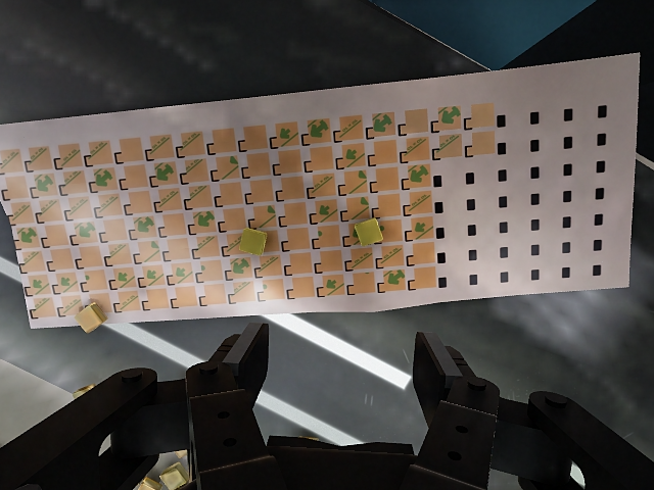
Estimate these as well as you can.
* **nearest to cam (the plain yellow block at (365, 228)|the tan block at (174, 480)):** plain yellow block
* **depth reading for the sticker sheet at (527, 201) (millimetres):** 181
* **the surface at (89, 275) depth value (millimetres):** 198
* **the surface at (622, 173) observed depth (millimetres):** 177
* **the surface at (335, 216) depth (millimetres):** 187
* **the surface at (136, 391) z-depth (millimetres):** 99
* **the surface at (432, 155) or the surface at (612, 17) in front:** surface at (432, 155)
